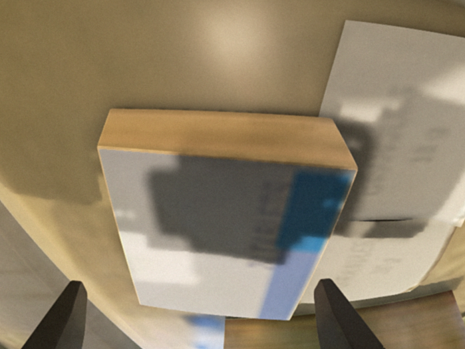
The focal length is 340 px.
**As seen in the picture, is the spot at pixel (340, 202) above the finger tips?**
yes

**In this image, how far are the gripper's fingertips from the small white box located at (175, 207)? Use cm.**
3.4 centimeters

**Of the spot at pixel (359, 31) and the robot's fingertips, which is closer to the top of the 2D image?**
the spot at pixel (359, 31)

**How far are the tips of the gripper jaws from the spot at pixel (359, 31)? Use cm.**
10.0 centimeters

